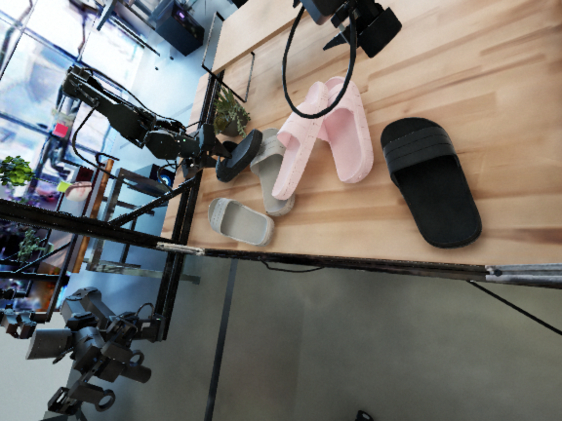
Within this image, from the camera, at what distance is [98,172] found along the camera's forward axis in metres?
1.694

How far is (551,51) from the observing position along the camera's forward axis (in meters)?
0.402

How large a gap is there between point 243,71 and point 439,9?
59.4 centimetres

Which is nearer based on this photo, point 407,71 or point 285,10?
point 407,71

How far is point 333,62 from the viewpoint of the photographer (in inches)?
25.66

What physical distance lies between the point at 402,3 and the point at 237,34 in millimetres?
403

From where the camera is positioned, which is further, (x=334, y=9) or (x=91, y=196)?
(x=91, y=196)

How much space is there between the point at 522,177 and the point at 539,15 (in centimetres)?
26.6

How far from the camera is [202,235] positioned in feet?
2.528

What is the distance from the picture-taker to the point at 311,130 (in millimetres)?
507

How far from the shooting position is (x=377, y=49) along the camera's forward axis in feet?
1.069

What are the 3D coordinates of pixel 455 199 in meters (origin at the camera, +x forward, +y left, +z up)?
(0.395, -0.250, 0.017)

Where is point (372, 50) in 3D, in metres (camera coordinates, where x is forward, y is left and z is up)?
(0.330, -0.111, 0.202)

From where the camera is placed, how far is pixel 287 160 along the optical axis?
0.571 metres

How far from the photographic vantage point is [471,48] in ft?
1.534

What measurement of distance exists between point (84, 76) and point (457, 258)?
0.888m

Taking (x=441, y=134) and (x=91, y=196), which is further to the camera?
(x=91, y=196)
